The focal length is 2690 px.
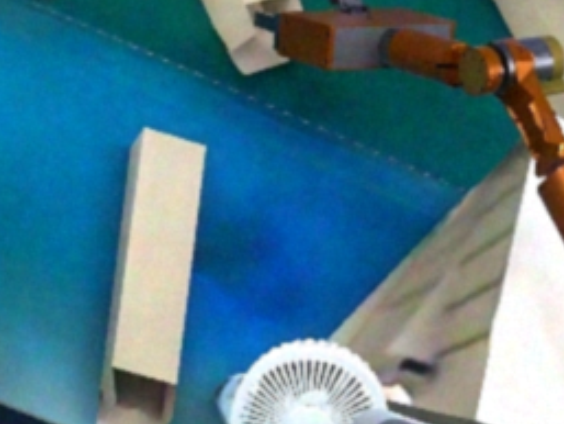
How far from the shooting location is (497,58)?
2.508m

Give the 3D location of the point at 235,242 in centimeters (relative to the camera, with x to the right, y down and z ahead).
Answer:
(-4.6, 3.1, 267.4)

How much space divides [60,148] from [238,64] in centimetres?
23.6

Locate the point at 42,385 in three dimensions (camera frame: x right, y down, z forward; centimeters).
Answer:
(-22.5, 16.3, 251.6)

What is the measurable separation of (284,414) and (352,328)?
0.688 feet

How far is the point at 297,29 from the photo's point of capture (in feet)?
8.590

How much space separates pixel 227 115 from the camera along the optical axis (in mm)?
2730

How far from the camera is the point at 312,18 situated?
2.610 metres

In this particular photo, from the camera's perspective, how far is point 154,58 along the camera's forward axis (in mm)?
2718

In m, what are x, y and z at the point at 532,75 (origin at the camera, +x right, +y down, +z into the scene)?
(0.233, -0.127, 2.522)

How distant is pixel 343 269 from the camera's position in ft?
8.922

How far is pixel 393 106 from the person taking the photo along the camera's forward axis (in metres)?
2.837

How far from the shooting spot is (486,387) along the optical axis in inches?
96.74

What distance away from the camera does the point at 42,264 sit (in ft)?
8.422

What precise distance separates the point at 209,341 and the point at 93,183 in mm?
192
